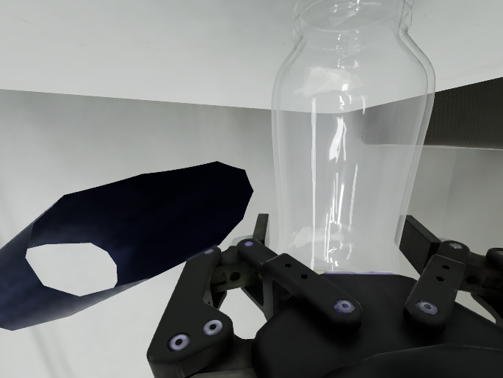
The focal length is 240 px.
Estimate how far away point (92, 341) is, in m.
0.604
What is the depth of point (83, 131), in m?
0.496
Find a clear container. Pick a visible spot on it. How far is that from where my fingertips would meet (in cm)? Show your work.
Where the fingertips would meet: pixel (332, 218), depth ≈ 17.2 cm
Clear container: pixel (349, 47), depth ≈ 9.7 cm
Ahead = object depth - fingertip depth = 9.7 - 17.2 = -7.5 cm
Right of the fingertips ≈ -0.7 cm
Down from the fingertips ≈ -7.0 cm
Straight-line distance = sqrt(ahead^2 + right^2 + down^2) = sqrt((-7.5)^2 + (-0.7)^2 + (-7.0)^2) = 10.3 cm
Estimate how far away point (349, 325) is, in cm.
6.9
